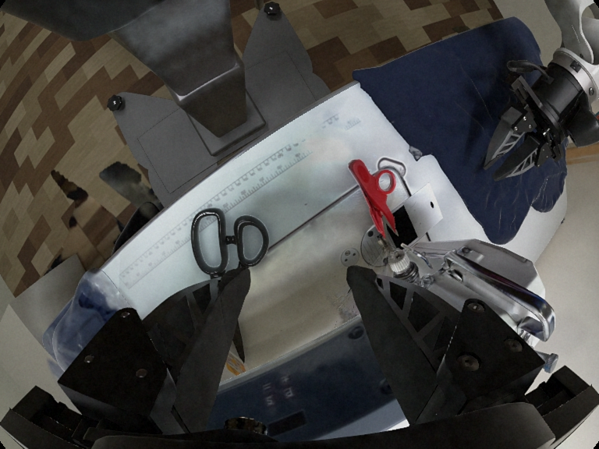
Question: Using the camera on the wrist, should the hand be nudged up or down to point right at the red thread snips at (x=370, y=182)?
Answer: up

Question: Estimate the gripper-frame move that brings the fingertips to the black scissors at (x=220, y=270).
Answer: left: 8.3 cm, then down: 7.0 cm, then forward: 14.9 cm

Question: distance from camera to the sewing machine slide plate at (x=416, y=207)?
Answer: about 32.8 cm

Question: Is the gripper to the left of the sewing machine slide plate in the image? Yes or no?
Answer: yes

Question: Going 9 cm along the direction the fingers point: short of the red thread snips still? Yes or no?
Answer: yes

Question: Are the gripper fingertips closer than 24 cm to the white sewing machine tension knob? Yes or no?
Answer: yes

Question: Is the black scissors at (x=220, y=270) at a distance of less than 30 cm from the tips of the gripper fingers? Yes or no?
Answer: yes

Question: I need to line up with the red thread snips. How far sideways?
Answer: right: 9.6 cm

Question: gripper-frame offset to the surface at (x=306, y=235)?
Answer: right: 1.8 cm, then down: 3.9 cm, then forward: 18.0 cm

